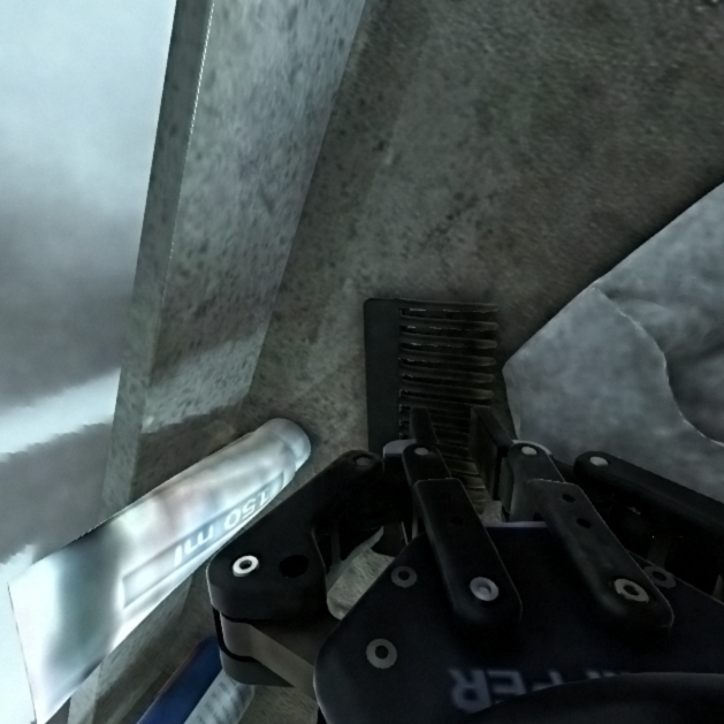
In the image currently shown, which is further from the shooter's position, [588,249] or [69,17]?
[588,249]

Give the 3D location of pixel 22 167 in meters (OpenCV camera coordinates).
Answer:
(-0.084, -0.048, 0.097)

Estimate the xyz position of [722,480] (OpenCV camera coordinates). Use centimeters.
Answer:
(11.0, 3.6, 11.7)

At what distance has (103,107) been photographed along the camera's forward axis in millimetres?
106

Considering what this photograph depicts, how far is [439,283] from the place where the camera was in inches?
7.11

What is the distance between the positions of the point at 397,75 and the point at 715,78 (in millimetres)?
111

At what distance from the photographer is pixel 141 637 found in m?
0.274

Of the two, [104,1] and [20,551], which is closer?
[104,1]

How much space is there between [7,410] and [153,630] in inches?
9.98

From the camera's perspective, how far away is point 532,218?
0.160 m

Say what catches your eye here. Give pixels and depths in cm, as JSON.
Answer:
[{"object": "white tube", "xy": [76, 600], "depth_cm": 11.8}]

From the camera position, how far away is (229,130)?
0.132 m

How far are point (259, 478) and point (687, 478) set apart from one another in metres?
0.165

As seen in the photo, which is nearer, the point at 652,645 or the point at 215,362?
the point at 652,645

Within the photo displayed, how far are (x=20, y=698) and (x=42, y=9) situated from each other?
322 millimetres

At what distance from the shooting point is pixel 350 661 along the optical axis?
2.45 inches

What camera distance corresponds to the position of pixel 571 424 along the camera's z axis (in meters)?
0.145

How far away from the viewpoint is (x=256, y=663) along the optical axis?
7.8 centimetres
